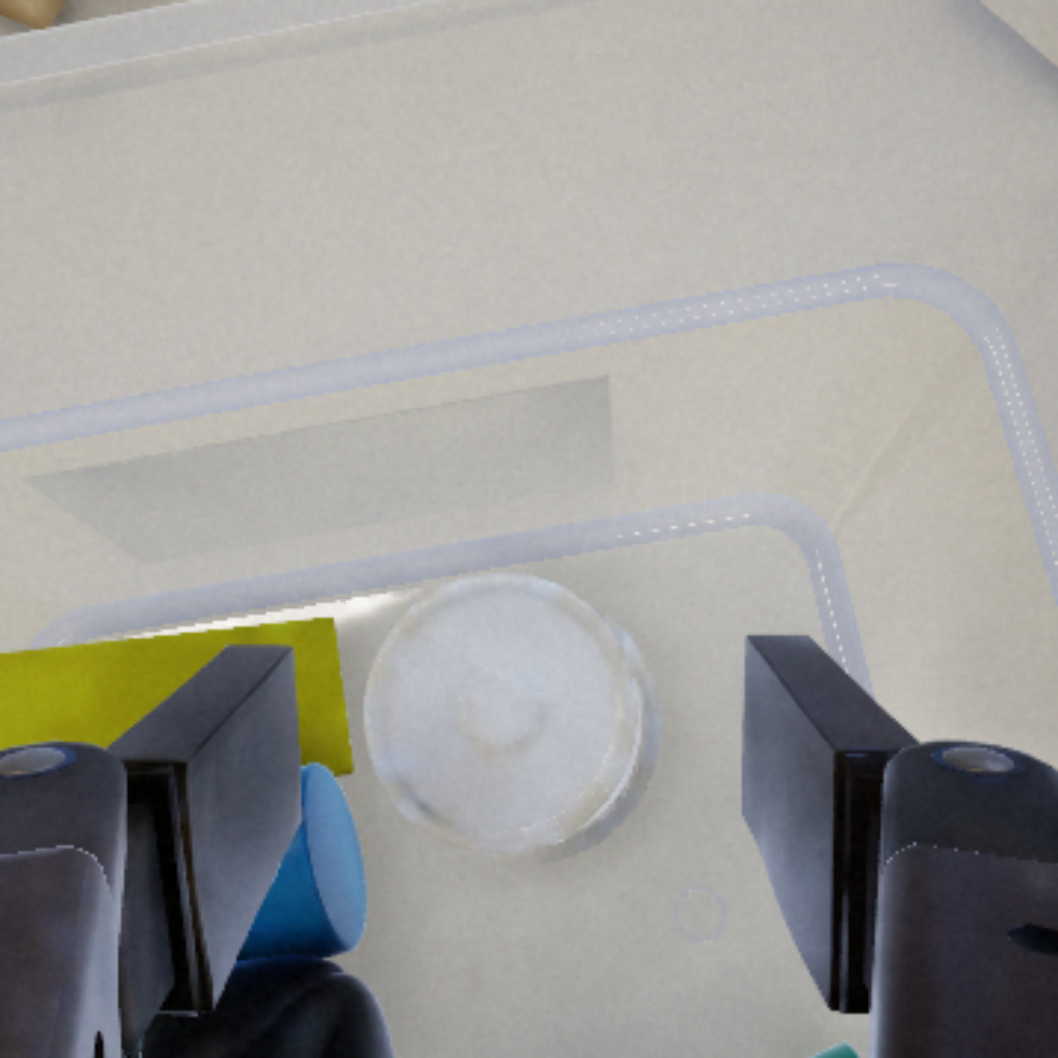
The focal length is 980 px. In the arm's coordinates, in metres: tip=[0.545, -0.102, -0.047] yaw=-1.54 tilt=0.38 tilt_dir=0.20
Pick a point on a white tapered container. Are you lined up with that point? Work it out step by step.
White tapered container: at (545, 758)
Where the gripper would land: (532, 732)
Error right in the image ≈ 0.001 m
Error up in the image ≈ -0.003 m
Image right, in the arm's axes = (cos(yaw), sin(yaw)) = (cos(-1.54), sin(-1.54)) = (0.031, -1.000)
Image up, in the arm's axes = (-sin(yaw), cos(yaw)) = (1.000, 0.031)
Move = error right × image right + error up × image up = 0.001 × (0.031, -1.000) + (-0.003) × (1.000, 0.031) = (-0.003, -0.001) m
Goal = tip + move = (0.545, -0.102) + (-0.003, -0.001) = (0.542, -0.103) m
Length of the move = √((-0.003)² + (-0.001)²) = 0.003 m
Lined up (within 0.02 m)? 0.003 < 0.02, so yes
